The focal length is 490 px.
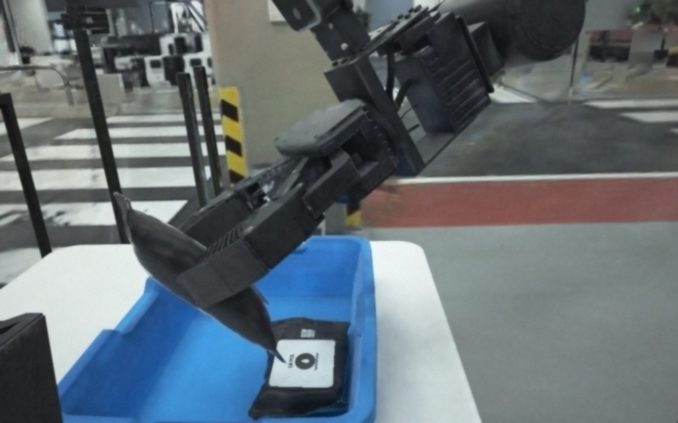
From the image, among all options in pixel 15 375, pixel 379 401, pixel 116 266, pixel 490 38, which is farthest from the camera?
pixel 116 266

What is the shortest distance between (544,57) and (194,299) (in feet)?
1.037

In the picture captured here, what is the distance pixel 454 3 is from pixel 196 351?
0.429m

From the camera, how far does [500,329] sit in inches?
72.49

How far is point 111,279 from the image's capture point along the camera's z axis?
0.690 metres

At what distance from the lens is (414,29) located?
0.354 meters

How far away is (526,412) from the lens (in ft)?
4.755

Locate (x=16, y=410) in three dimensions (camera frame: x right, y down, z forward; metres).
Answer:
(-0.047, 0.029, 0.071)

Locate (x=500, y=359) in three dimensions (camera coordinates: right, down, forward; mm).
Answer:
(556, 508, 1679)

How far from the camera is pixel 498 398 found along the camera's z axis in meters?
1.504

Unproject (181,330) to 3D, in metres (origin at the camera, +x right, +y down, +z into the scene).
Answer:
(-0.176, 0.133, 0.545)

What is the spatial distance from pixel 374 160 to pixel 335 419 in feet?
0.570

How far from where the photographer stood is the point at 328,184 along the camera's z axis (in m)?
0.292

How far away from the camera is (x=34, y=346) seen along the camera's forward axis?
0.075 meters

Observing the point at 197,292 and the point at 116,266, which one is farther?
the point at 116,266

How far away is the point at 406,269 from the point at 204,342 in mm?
293

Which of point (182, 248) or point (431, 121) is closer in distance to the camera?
point (182, 248)

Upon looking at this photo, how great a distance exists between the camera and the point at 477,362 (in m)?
1.667

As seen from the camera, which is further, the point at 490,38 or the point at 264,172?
the point at 490,38

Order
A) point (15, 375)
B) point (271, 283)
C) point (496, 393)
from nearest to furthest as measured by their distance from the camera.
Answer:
point (15, 375) < point (271, 283) < point (496, 393)

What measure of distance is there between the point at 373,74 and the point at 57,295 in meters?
0.550

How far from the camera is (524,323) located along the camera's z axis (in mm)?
1872

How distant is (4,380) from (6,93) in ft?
5.681
